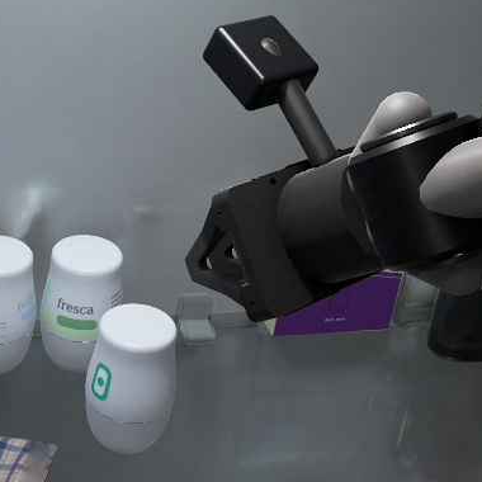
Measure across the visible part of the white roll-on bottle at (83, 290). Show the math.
Real size ≈ 7.0 cm
Endpoints: (73, 340), (96, 236)
Size in pixels = √((96 − 73)² + (340 − 236)²) = 107 px
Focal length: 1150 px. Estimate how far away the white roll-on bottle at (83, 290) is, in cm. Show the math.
Depth = focal length × real size ÷ size in pixels = 1150 × 7.0 ÷ 107 = 75.2 cm
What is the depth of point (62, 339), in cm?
74.1
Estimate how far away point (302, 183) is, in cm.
54.9
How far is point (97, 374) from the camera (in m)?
0.68
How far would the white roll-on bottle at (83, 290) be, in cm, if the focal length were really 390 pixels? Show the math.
Depth = focal length × real size ÷ size in pixels = 390 × 7.0 ÷ 107 = 25.5 cm
